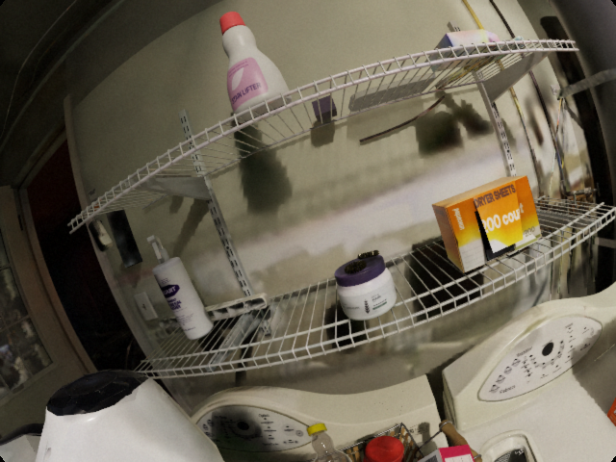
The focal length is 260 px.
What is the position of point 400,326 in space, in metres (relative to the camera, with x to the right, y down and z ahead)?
(0.283, 0.292, 0.731)

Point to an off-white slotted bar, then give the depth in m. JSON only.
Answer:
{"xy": [247, 302], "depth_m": 0.662}

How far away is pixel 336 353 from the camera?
2.517 feet

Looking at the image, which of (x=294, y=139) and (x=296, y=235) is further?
(x=296, y=235)

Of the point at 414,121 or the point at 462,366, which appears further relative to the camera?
the point at 414,121

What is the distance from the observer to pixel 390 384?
776mm

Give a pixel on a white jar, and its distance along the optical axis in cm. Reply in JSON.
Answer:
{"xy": [356, 304], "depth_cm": 40.7}

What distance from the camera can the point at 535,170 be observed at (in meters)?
0.592

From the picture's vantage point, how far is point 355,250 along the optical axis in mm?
702

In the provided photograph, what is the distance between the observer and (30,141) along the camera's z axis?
750 mm

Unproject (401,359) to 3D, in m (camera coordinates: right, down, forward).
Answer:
(0.307, 0.421, 0.753)

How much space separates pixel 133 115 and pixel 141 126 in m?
0.063

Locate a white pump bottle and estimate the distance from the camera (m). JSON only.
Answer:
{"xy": [178, 295], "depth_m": 0.552}

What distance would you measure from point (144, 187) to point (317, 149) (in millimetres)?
428

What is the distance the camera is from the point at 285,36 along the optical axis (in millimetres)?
607

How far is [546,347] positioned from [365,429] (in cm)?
41.6

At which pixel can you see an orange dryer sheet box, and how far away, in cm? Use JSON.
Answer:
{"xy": [486, 209], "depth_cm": 37.2}

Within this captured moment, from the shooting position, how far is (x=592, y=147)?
1.793 feet

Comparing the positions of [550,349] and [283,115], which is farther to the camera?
[283,115]

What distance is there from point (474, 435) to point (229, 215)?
807 millimetres

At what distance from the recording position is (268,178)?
0.688m
